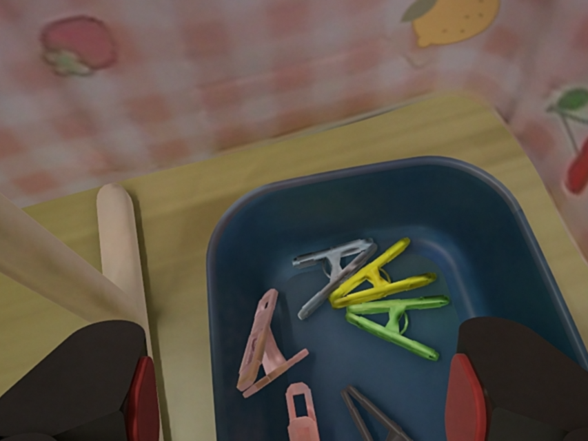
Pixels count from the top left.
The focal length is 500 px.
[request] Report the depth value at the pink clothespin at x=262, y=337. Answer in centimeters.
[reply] It's roughly 26.4 centimeters from the lens.
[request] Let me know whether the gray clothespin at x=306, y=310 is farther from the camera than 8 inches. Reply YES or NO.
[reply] YES
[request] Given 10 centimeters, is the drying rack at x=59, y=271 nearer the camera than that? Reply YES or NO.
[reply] NO
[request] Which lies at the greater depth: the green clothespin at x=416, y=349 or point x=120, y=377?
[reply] The more distant is the green clothespin at x=416, y=349.
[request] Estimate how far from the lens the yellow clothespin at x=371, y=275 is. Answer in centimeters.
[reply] Somewhere near 30.6 centimeters.
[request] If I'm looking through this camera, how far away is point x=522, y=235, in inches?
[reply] 10.1 inches or so.
